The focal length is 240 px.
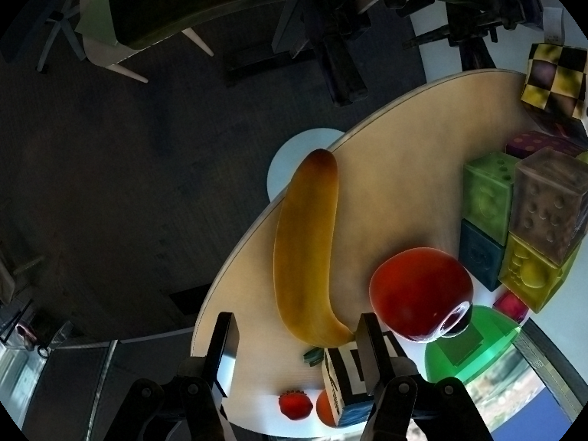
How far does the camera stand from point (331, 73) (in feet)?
0.713

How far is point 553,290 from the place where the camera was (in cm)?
10.6

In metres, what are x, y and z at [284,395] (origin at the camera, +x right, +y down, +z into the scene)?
(-0.013, 0.240, 0.265)

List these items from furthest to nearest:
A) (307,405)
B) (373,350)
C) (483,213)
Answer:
(307,405), (483,213), (373,350)

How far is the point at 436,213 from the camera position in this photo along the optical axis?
178mm

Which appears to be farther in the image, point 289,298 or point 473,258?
point 473,258

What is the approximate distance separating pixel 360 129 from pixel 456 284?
122mm

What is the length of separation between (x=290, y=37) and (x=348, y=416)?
3.185ft

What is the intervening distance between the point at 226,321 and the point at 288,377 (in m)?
0.217

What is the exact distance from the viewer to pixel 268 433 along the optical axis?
0.387 metres

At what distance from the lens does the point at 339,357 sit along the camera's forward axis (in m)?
0.202

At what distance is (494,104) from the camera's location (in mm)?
141

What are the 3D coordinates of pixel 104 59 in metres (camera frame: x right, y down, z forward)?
(-0.642, -0.546, 0.487)

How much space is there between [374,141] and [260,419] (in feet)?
1.537

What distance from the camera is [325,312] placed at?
0.156m

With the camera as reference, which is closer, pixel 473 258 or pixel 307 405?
pixel 473 258

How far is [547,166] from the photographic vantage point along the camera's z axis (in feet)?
0.304
